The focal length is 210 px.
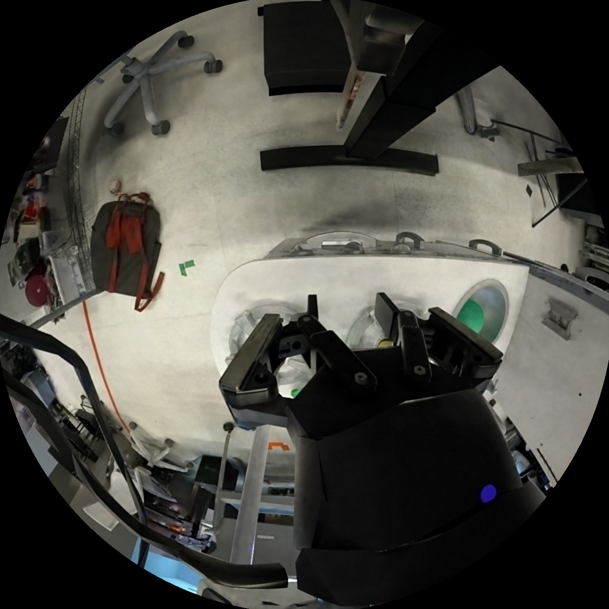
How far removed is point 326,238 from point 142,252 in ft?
2.258

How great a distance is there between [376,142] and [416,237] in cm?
26.1

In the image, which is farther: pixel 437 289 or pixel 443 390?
pixel 437 289

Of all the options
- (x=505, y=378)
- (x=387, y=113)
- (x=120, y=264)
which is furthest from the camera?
(x=120, y=264)

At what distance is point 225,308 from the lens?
0.278 meters

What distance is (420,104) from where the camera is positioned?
0.190 m

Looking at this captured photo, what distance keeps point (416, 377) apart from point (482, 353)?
4.9 centimetres

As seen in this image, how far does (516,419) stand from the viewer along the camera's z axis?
0.779 feet

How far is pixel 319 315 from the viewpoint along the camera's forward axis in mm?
281

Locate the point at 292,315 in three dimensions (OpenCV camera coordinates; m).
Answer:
(-0.008, 0.007, 0.141)

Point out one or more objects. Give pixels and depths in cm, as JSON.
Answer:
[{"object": "office chair", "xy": [155, 122], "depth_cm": 41.4}, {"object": "grey backpack", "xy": [120, 230], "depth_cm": 54.4}, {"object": "grey panel", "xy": [542, 270], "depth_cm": 24.7}]

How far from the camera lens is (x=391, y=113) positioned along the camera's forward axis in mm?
236

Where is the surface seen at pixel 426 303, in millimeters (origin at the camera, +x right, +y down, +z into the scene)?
(175, -2, 271)

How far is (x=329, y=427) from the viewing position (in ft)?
0.207

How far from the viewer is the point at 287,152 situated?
0.535 meters

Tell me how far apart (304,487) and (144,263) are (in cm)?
85.7

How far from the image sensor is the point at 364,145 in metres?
0.416

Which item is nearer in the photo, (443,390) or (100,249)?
(443,390)
